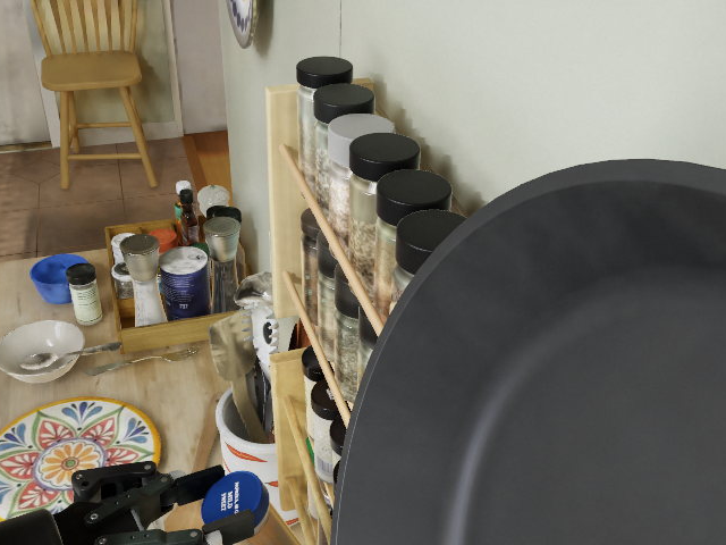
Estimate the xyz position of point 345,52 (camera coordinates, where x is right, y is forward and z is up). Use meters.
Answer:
(-0.016, 0.748, 0.206)

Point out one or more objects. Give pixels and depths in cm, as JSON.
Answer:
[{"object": "wooden spice shelf", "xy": [285, 293], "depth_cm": 76.0}]

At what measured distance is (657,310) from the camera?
0.239 meters

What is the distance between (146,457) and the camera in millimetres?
1223

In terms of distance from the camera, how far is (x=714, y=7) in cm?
28.5

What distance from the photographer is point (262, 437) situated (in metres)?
1.127

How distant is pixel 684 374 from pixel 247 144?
126.4 centimetres

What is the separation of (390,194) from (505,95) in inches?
3.38

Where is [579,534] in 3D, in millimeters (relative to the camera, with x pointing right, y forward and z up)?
(71, 261, -86)

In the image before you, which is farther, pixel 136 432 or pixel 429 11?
pixel 136 432

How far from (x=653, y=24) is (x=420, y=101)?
0.274m

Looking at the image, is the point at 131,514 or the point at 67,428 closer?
the point at 131,514

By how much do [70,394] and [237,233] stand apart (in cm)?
38.9

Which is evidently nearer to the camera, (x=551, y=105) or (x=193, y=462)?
(x=551, y=105)

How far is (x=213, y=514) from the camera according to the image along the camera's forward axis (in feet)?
1.914

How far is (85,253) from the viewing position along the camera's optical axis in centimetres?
169.7

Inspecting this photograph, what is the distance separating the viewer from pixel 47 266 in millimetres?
1592

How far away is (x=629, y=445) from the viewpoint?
245mm
